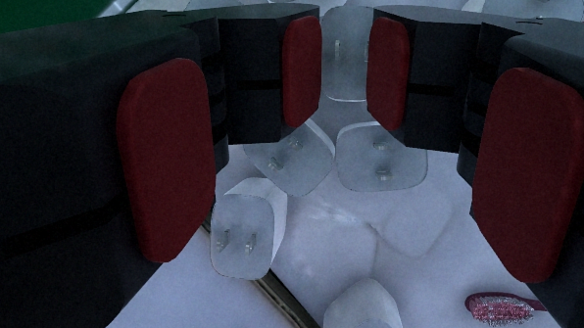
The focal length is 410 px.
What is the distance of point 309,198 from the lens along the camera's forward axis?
23.4 centimetres

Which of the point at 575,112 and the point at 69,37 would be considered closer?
the point at 575,112

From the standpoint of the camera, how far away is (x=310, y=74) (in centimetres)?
13.6

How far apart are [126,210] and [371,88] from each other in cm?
9.9

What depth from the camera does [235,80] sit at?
0.119 metres

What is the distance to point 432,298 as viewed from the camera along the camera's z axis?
23.3 centimetres

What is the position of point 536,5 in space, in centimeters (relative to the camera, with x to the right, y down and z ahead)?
(10.3, -6.7, 16.3)

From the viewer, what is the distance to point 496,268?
8.90 inches

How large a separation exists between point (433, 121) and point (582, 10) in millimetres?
104

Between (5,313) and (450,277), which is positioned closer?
(5,313)

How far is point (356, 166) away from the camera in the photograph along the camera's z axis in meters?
0.182

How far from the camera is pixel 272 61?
11.7 centimetres

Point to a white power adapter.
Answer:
(234, 221)

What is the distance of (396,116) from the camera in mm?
122

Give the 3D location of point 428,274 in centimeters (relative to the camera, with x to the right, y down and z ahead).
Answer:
(7.9, 6.4, 23.2)

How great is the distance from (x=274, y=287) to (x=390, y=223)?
0.078 meters

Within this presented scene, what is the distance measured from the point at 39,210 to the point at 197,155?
3.1cm

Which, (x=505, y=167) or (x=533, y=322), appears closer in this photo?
(x=505, y=167)
